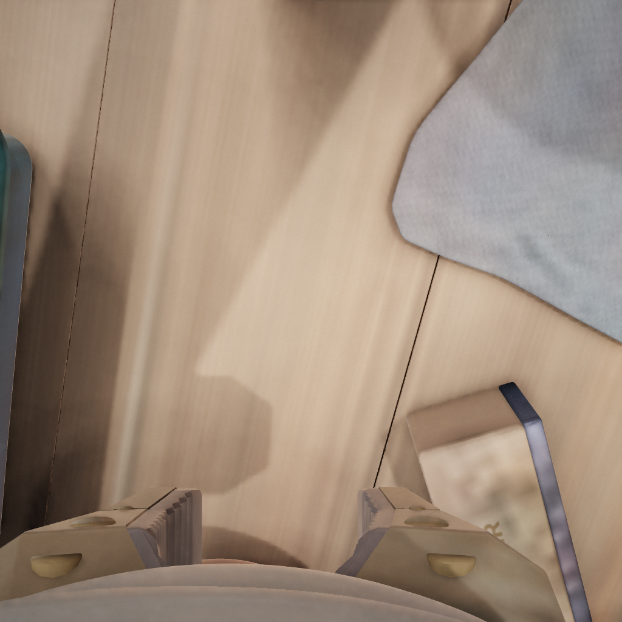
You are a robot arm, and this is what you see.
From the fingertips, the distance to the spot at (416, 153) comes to 16.0 cm.
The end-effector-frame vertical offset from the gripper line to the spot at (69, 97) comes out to 14.4 cm up.
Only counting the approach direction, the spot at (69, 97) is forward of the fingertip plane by 9.3 cm.
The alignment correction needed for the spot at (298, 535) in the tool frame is 0.2 cm right and 4.7 cm down.
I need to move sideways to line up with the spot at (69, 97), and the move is 8.7 cm left.
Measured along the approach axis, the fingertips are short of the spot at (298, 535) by 15.2 cm.
